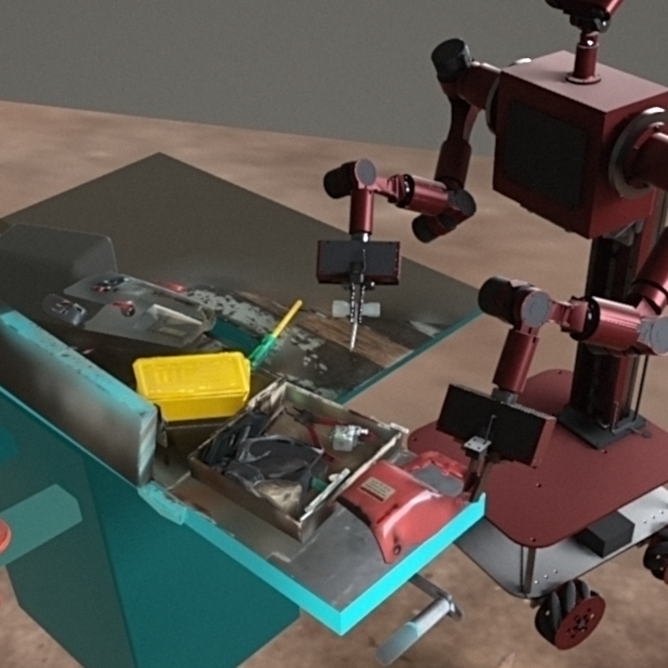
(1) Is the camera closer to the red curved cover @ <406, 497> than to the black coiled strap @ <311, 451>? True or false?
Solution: true
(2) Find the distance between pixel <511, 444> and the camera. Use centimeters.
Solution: about 147 centimetres
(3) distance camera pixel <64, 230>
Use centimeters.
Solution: about 210 centimetres
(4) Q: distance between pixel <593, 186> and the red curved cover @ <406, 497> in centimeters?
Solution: about 94 centimetres
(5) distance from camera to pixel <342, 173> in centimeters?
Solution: about 204 centimetres
